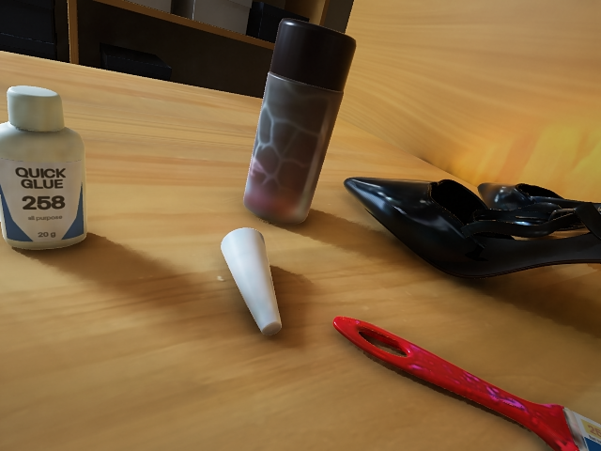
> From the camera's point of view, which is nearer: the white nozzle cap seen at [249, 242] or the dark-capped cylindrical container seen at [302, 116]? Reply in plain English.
Comparing the white nozzle cap seen at [249, 242] and the dark-capped cylindrical container seen at [302, 116], the smaller distance from the camera belongs to the white nozzle cap.
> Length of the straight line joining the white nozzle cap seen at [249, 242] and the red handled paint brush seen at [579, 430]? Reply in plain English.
Taking depth into account, the white nozzle cap seen at [249, 242] and the red handled paint brush seen at [579, 430] are 15.7 cm apart.
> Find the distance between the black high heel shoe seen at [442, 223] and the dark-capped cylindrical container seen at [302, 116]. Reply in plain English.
The 3D distance between the black high heel shoe seen at [442, 223] and the dark-capped cylindrical container seen at [302, 116] comes to 11.9 cm.
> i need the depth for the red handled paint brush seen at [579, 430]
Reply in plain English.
From the lens, the red handled paint brush seen at [579, 430] is about 13.3 cm away.
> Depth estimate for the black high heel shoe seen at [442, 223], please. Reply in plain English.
In this image, the depth of the black high heel shoe seen at [442, 223] is roughly 23.5 cm.
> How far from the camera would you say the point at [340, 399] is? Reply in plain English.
The estimated depth of the point at [340, 399] from the camera is 12.8 cm.
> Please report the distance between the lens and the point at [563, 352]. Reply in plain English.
The distance from the camera to the point at [563, 352] is 19.1 cm.
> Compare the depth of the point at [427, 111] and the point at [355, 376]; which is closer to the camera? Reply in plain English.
Out of the point at [427, 111] and the point at [355, 376], closest to the camera is the point at [355, 376].
